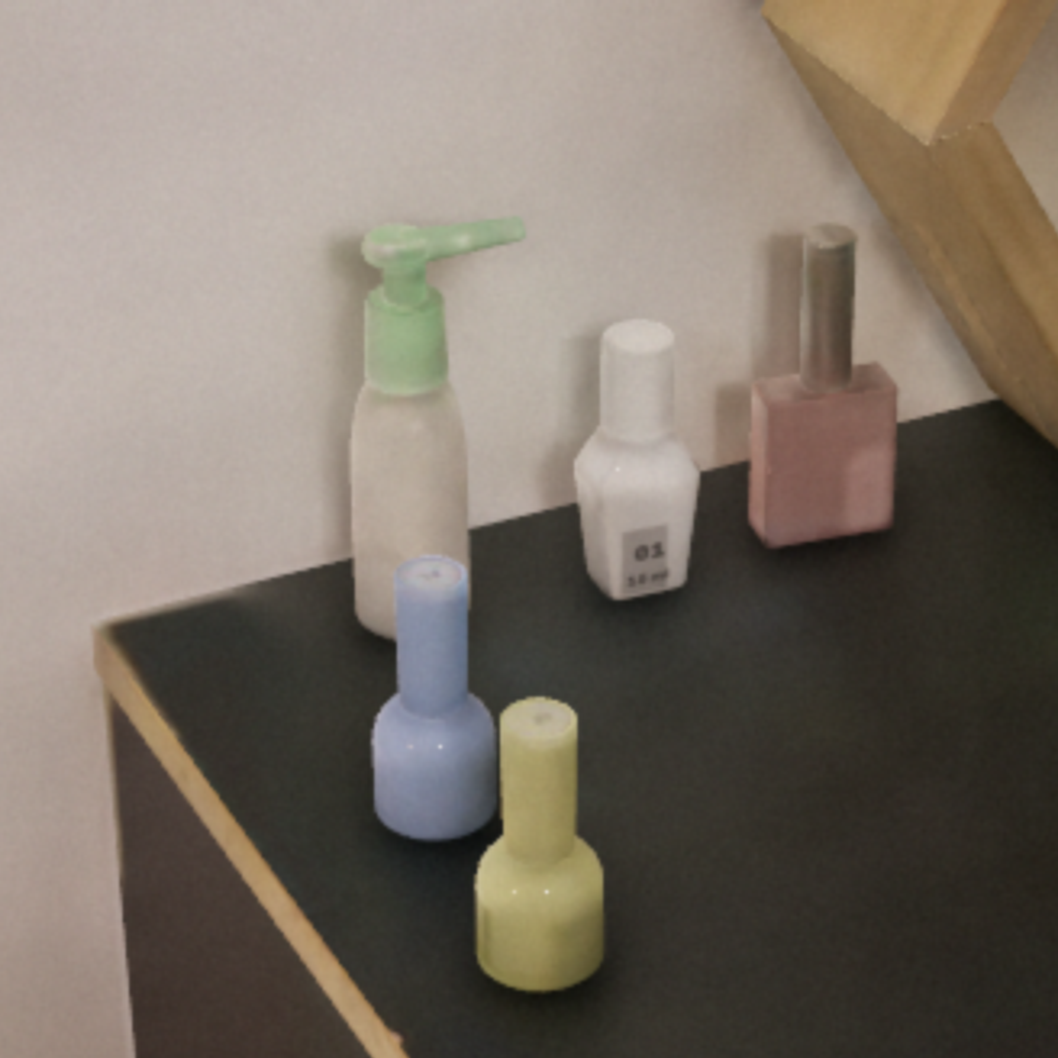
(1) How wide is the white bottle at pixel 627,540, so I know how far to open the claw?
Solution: ~3.0 cm
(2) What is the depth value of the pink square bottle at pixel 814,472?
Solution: ~118.1 cm
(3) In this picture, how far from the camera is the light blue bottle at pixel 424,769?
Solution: ~106.3 cm
